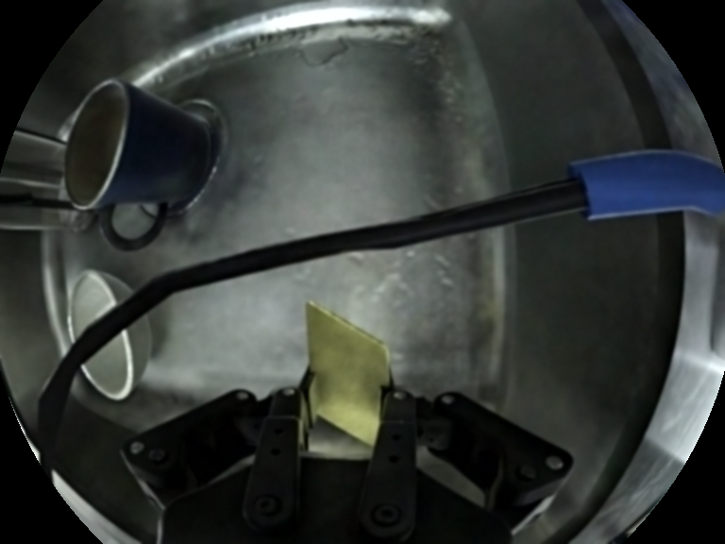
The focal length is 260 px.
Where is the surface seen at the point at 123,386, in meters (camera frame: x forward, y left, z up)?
(0.144, 0.214, -0.102)

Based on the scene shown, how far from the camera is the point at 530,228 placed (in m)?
0.127

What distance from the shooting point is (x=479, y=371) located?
175 mm

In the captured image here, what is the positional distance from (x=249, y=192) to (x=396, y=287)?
129 mm

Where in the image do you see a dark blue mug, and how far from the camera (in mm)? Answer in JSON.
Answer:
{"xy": [159, 153], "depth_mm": 119}

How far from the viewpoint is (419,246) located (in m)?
0.174

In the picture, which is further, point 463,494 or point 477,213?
point 463,494

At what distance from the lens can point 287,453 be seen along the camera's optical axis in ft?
0.176

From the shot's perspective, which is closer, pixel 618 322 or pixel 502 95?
pixel 618 322

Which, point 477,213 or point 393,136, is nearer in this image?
point 477,213

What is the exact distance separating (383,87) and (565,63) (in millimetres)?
135

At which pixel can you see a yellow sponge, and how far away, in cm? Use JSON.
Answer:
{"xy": [354, 370], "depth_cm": 10.8}

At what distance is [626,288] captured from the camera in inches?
2.44

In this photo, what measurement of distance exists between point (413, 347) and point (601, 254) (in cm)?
13.7

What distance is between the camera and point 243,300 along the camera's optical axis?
0.181m

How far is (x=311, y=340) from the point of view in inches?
4.45

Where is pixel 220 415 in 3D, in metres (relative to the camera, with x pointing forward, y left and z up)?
(0.073, 0.050, -0.051)

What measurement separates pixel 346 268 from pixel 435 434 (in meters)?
0.121

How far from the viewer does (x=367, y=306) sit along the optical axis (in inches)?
7.06
